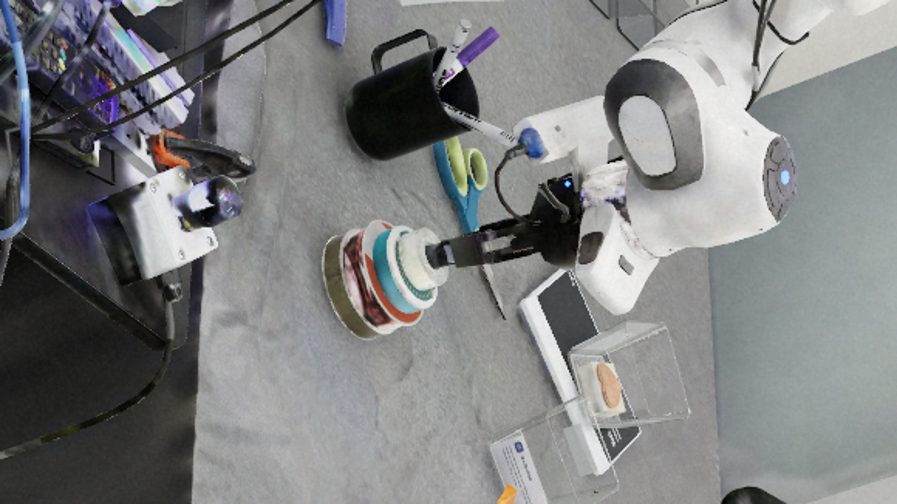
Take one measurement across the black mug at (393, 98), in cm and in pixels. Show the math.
Physical size ≈ 12.4 cm
Edges: (345, 116), (468, 71)
Size in pixels = sqrt((468 - 345)^2 + (116 - 71)^2) = 131 px
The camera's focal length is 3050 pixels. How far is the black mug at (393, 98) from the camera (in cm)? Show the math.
Distance from the camera = focal length * physical size / size in pixels = 3050 * 12.4 / 131 = 288.7 cm
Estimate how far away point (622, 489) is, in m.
3.12
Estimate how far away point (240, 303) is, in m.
2.57
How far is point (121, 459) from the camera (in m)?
2.49
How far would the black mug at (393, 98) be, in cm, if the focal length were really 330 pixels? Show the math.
Distance from the camera = focal length * physical size / size in pixels = 330 * 12.4 / 131 = 31.2 cm
